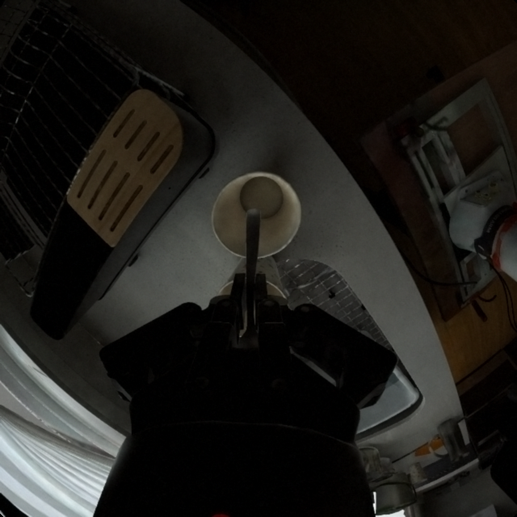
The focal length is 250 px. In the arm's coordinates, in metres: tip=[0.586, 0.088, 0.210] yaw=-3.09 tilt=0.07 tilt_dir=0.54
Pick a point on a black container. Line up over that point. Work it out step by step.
Black container: at (86, 263)
Spot straight below the gripper: (262, 218)
Gap right in the image ≈ -0.205 m
Gap up in the image ≈ -0.017 m
Image right, in the arm's axes = (cos(yaw), sin(yaw)) = (cos(-3.09), sin(-3.09)) = (-0.999, -0.052)
Image up, in the arm's axes = (-sin(yaw), cos(yaw)) = (0.052, -0.999)
Move = gap right * image right + gap up * image up = -0.205 * (-0.999, -0.052) + (-0.017) * (0.052, -0.999) = (0.204, 0.028) m
New position = tip + move = (0.586, 0.088) + (0.204, 0.028) = (0.790, 0.116) m
Length of the move = sqrt(0.204^2 + 0.028^2) = 0.206 m
Lined up before moving (within 0.02 m)? 0.206 >= 0.02, so no
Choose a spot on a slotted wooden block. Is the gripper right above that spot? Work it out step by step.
Slotted wooden block: at (100, 190)
Spot straight below the gripper: (262, 218)
Gap right in the image ≈ -0.115 m
Gap up in the image ≈ 0.072 m
Image right, in the arm's axes = (cos(yaw), sin(yaw)) = (cos(-3.09), sin(-3.09)) = (-0.999, -0.052)
Image up, in the arm's axes = (-sin(yaw), cos(yaw)) = (0.052, -0.999)
Move = gap right * image right + gap up * image up = -0.115 * (-0.999, -0.052) + 0.072 * (0.052, -0.999) = (0.119, -0.066) m
New position = tip + move = (0.586, 0.088) + (0.119, -0.066) = (0.705, 0.022) m
Length of the move = sqrt(0.119^2 + (-0.066)^2) = 0.136 m
Lined up (within 0.02 m)? 0.136 >= 0.02, so no
